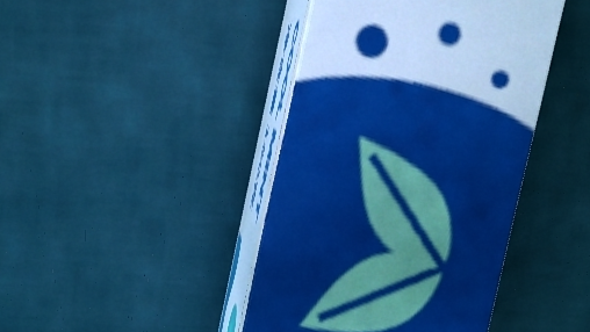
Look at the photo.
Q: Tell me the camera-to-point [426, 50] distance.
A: ~7.1 inches
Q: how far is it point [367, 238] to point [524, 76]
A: ~1.9 inches
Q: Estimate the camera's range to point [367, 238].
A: ~7.2 inches
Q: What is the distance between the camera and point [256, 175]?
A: ~8.3 inches
